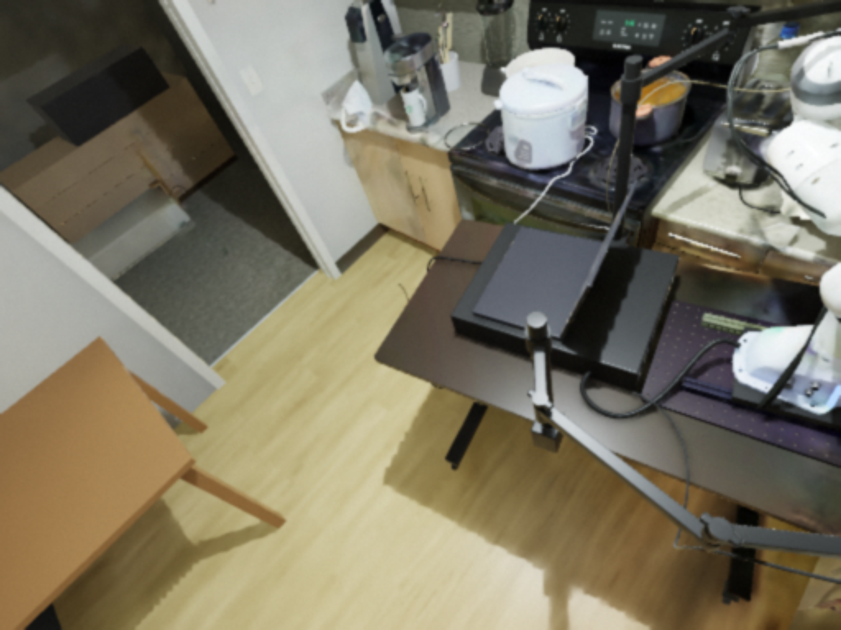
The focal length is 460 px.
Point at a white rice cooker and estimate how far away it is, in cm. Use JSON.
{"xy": [546, 133], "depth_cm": 142.3}
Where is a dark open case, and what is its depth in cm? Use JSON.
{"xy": [552, 273], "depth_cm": 121.7}
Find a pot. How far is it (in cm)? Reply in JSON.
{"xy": [661, 120], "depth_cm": 141.9}
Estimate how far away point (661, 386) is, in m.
1.064
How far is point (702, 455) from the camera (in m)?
0.967
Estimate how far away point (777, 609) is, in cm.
143.5
